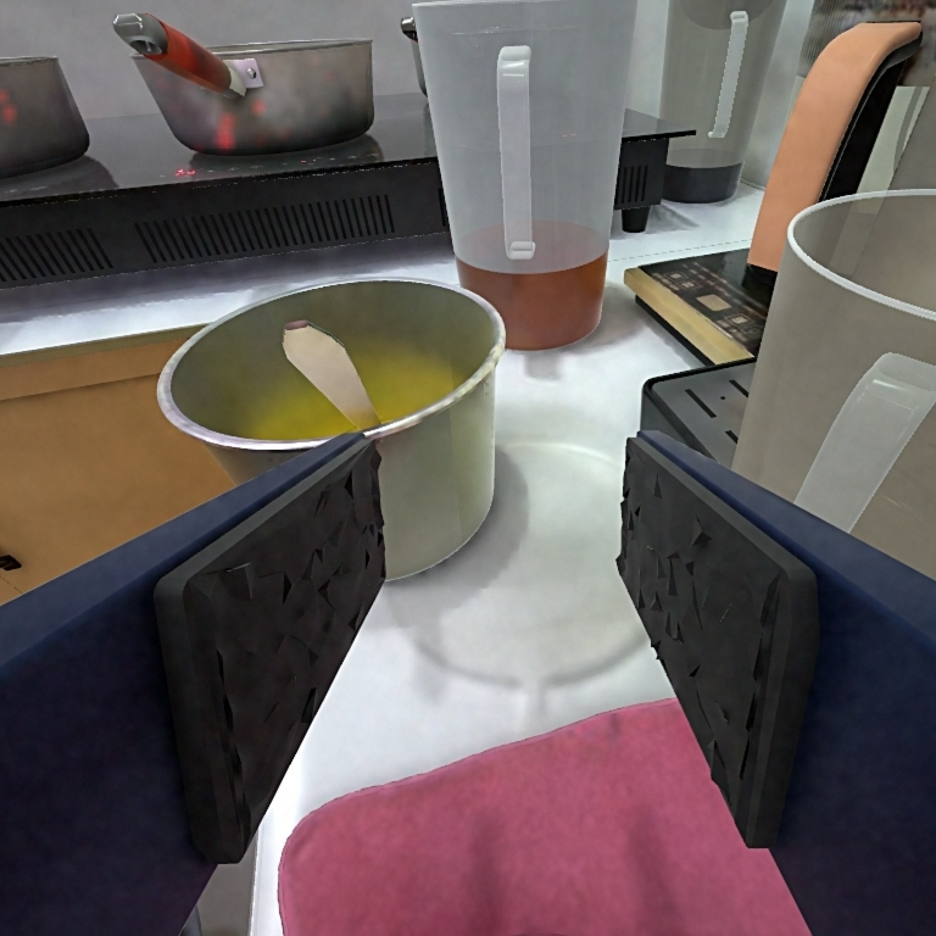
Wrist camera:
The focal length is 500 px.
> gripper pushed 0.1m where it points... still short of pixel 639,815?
Nope.
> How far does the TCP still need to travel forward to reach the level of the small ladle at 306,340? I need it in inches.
1.4in.
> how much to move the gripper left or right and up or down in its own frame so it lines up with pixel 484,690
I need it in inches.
0.4in left, 4.3in down.
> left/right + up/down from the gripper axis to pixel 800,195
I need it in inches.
6.5in right, 4.1in up.
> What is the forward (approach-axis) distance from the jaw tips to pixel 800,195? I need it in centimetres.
22.3cm.
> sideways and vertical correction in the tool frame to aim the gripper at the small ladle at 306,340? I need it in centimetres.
4.5cm left, 2.8cm up.
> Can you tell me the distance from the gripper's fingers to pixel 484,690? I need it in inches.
5.5in.
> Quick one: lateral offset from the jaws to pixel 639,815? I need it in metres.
0.043m right.
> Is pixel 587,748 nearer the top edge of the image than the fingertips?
Nope.
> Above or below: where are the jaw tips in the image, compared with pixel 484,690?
Above.
